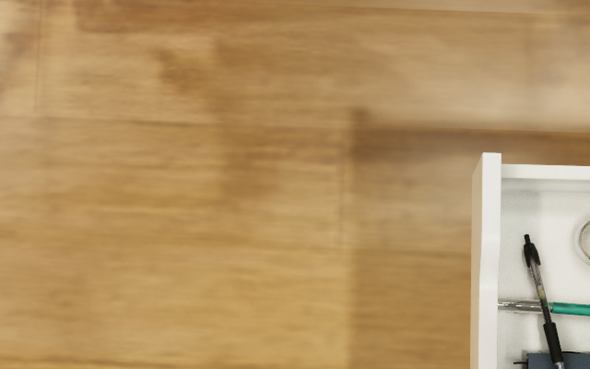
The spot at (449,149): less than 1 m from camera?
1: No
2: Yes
1: No
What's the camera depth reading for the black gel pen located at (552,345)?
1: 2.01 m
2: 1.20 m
1: 2.01 m
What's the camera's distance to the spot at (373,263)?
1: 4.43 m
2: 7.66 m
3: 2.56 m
3: 2.56 m
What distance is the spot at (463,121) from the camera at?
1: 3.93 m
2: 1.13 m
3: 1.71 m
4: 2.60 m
4: 2.60 m
